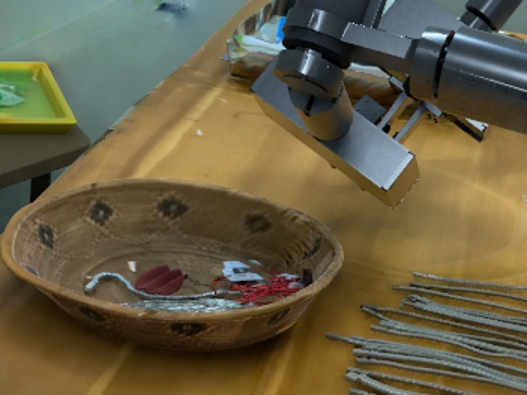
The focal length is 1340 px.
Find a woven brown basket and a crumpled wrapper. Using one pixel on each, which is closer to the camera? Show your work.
Woven brown basket: pixel (116, 230), depth ≈ 127.5 cm
Crumpled wrapper: pixel (2, 95), depth ≈ 230.8 cm
Comparison: 127.5 < 230.8
Answer: woven brown basket
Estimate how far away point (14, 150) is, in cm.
214.7
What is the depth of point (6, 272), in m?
1.199
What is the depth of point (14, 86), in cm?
239.3
